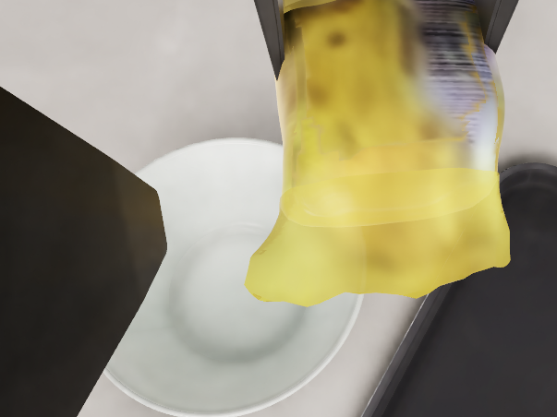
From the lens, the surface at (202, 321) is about 27.4 centimeters away.
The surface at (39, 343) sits 6.0 centimeters from the camera.
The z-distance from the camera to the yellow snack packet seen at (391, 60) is 14.7 centimeters.
